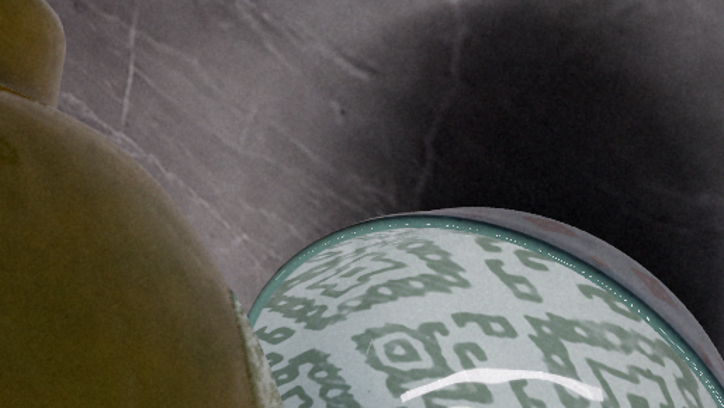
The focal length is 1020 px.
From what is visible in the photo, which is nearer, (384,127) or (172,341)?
(172,341)

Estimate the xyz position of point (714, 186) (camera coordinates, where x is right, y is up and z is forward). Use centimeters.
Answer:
(7.8, 0.4, 22.7)

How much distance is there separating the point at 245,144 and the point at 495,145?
7.3 centimetres

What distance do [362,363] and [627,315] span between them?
68 mm

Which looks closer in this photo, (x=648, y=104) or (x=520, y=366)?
(x=648, y=104)

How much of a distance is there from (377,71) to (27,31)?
180 mm

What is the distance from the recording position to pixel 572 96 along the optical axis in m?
0.234

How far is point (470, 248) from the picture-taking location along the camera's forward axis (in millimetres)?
237

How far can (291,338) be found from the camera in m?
0.238

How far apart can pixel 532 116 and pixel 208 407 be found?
0.189 m

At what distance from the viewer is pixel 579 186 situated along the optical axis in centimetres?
24.1

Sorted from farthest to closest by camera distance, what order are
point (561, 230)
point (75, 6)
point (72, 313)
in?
point (75, 6) → point (561, 230) → point (72, 313)

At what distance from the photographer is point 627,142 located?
0.232 meters

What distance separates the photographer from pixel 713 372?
178 mm

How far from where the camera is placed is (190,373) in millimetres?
61

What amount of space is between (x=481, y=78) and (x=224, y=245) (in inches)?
3.84

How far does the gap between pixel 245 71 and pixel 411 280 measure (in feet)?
0.242

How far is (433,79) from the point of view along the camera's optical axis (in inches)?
9.78

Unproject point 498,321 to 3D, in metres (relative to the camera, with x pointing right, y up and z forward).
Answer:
(0.033, -0.029, 0.251)

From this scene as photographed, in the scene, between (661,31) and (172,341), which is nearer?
(172,341)

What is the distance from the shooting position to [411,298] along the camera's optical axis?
0.826 feet

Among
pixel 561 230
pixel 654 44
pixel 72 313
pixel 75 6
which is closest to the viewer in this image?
pixel 72 313

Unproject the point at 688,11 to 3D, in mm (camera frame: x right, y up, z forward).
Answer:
(69, 41, 216)
